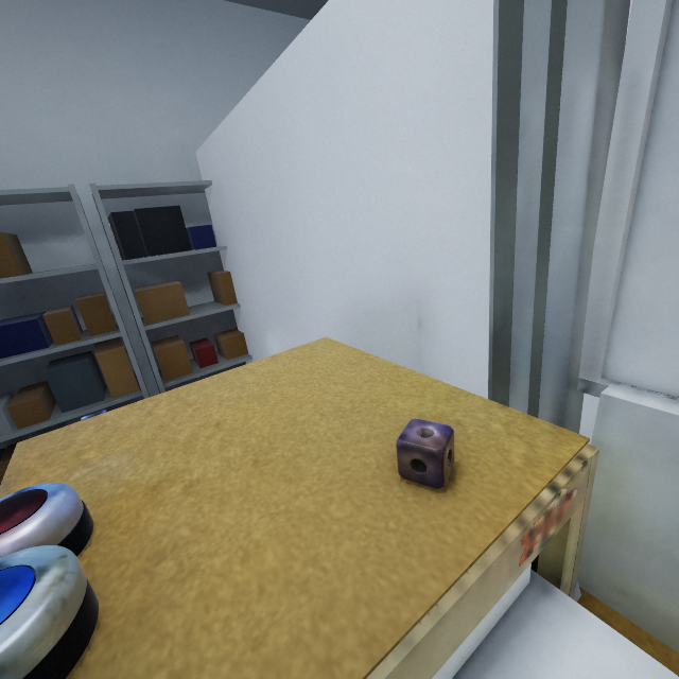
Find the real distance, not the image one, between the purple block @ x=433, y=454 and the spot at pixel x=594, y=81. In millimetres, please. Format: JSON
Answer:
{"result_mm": 276}
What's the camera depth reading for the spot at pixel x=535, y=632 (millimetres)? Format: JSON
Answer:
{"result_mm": 241}
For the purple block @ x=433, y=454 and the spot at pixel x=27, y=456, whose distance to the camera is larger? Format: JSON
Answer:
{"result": "spot at pixel x=27, y=456"}
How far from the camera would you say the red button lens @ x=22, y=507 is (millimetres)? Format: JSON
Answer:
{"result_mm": 214}
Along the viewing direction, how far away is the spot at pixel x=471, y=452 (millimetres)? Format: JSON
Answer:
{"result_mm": 267}
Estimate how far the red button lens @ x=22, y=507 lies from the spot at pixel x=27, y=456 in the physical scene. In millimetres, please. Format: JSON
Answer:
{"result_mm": 178}
